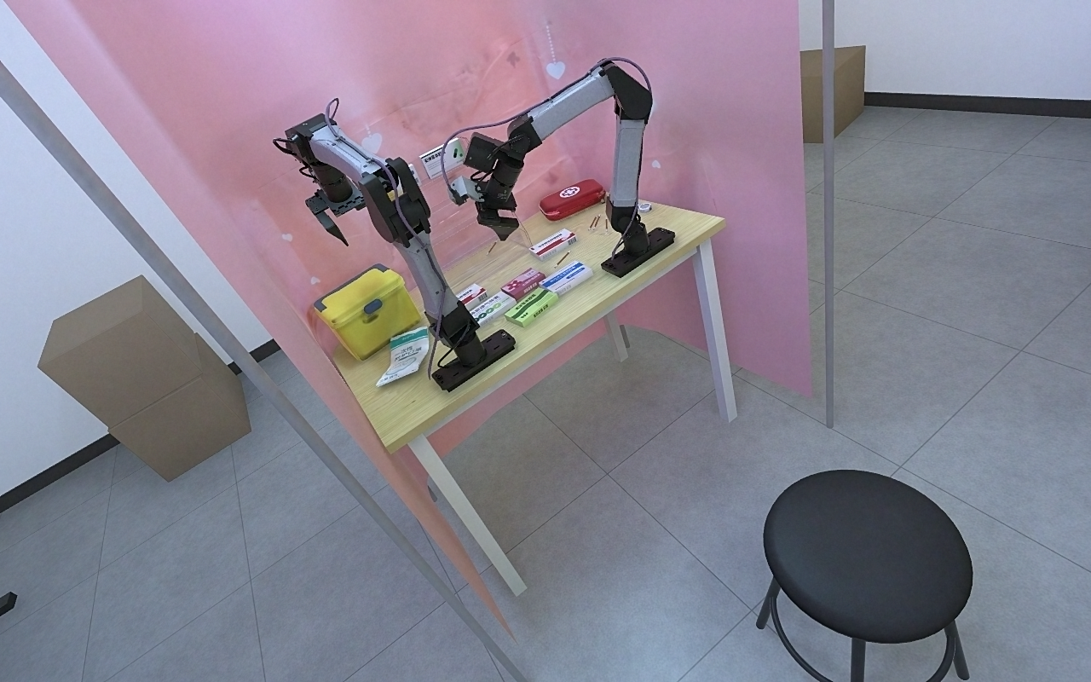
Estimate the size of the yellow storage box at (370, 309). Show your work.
Actual size ≈ 21.1 cm
Edges: (335, 334), (404, 286)
Size in the image = sqrt((404 - 335)^2 + (334 - 286)^2) = 84 px
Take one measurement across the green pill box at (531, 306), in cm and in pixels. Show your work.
Actual size ≈ 12.7 cm
Edges: (512, 323), (551, 291)
Size in the image = sqrt((551 - 512)^2 + (323 - 291)^2) = 50 px
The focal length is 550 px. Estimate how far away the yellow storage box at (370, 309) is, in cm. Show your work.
Depth = focal length * actual size / size in the image = 550 * 21.1 / 84 = 138.2 cm
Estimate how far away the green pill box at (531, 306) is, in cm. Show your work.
Depth = focal length * actual size / size in the image = 550 * 12.7 / 50 = 139.7 cm
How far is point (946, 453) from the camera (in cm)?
152.2
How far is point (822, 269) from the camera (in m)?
2.281
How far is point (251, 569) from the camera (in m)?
2.005
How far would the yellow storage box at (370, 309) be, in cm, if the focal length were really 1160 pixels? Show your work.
Depth = focal length * actual size / size in the image = 1160 * 21.1 / 84 = 291.4 cm
